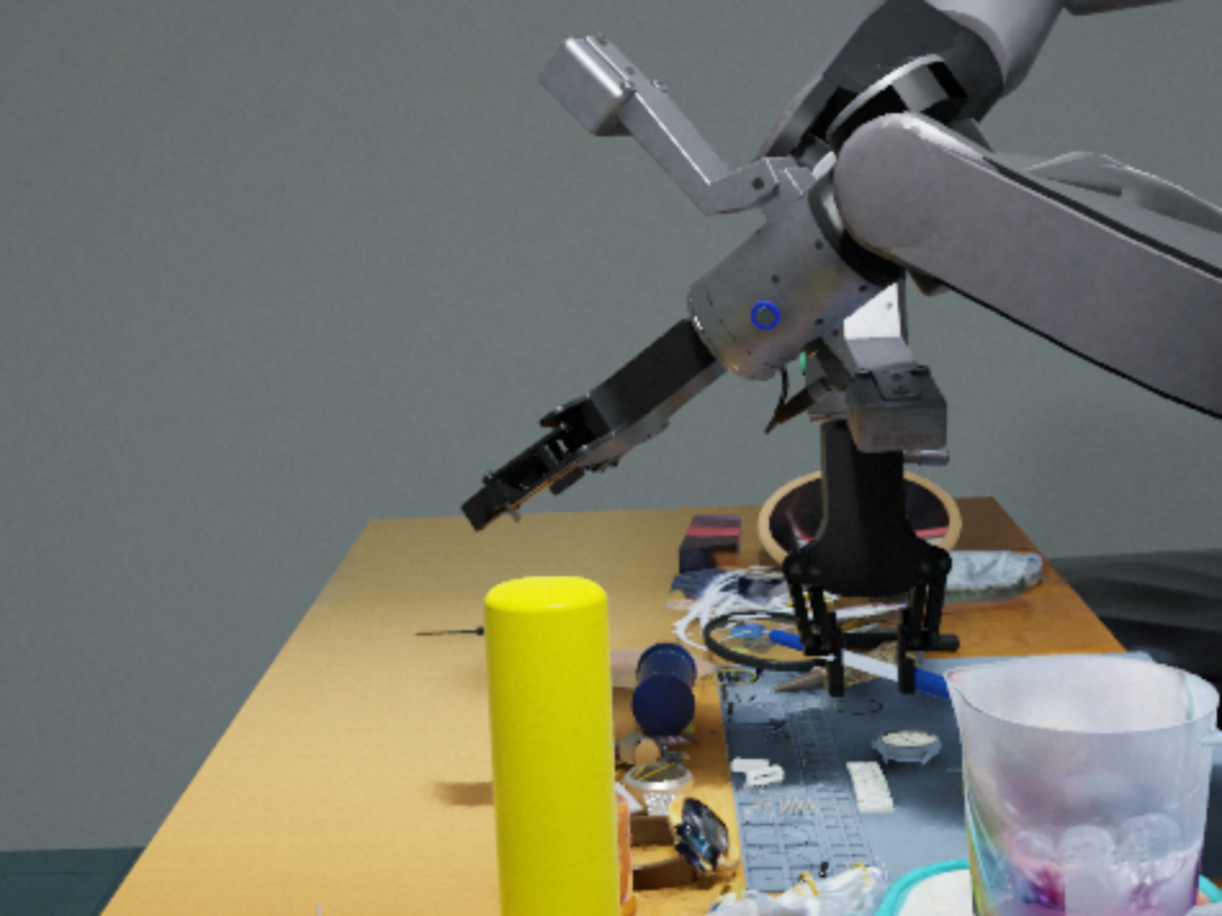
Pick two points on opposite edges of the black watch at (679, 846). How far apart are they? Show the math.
Actual span ≈ 4.1 cm
Edge pixels: (668, 803), (689, 884)
Span in the image = √((689 − 668)² + (884 − 803)²) = 84 px
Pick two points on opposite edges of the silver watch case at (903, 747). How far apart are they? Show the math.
Actual span ≈ 3.8 cm
Edge pixels: (872, 747), (940, 747)
Span in the image = 940 − 872 = 68 px
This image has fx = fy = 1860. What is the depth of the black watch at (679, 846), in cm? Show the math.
Depth = focal length × actual span / span in the image = 1860 × 4.1 / 84 = 90.8 cm
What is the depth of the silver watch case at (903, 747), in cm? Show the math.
Depth = focal length × actual span / span in the image = 1860 × 3.8 / 68 = 103.9 cm
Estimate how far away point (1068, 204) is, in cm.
72.1
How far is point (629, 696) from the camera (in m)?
1.192
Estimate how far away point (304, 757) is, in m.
1.102
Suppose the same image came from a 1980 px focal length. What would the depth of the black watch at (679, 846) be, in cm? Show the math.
Depth = focal length × actual span / span in the image = 1980 × 4.1 / 84 = 96.6 cm
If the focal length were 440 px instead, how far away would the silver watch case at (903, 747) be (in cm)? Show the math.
Depth = focal length × actual span / span in the image = 440 × 3.8 / 68 = 24.6 cm
